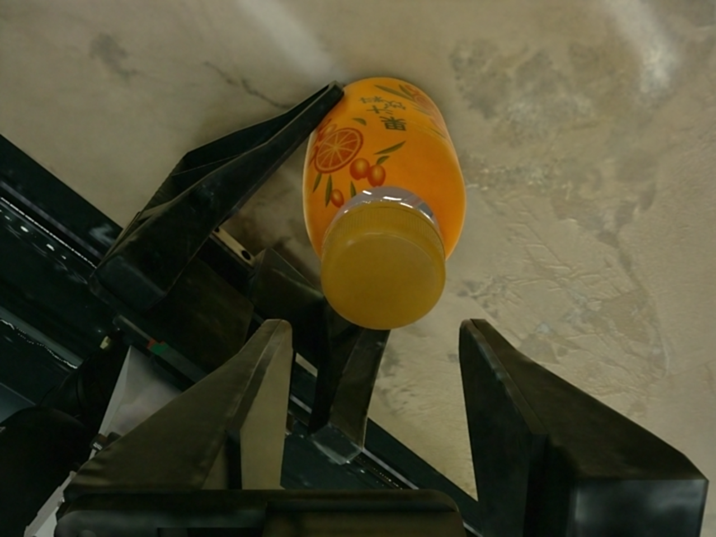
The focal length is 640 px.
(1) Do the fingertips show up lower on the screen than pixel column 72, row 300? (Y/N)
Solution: Y.
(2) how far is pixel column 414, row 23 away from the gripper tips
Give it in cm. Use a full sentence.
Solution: The Euclidean distance from the gripper fingertips to pixel column 414, row 23 is 16 cm.
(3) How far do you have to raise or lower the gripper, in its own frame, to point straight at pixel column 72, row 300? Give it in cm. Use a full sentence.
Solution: The gripper's vertical error to pixel column 72, row 300, expressed in its own frame, is 4 cm down.
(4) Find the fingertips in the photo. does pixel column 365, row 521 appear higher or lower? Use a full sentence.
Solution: Pixel column 365, row 521 is lower in the photo.
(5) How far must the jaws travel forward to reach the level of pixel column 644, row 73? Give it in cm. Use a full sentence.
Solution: The approach-axis offset between the TCP and pixel column 644, row 73 is 13 cm.
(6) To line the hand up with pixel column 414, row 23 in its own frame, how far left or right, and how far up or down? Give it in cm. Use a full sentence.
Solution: Aligning the claw with pixel column 414, row 23 in the gripper's frame takes 2 cm right and 10 cm up.
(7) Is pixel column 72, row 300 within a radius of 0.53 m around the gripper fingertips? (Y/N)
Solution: Y
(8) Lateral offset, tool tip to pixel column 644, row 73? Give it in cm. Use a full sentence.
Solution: Seen from the wrist camera, pixel column 644, row 73 is offset from the fingertips by 12 cm right.
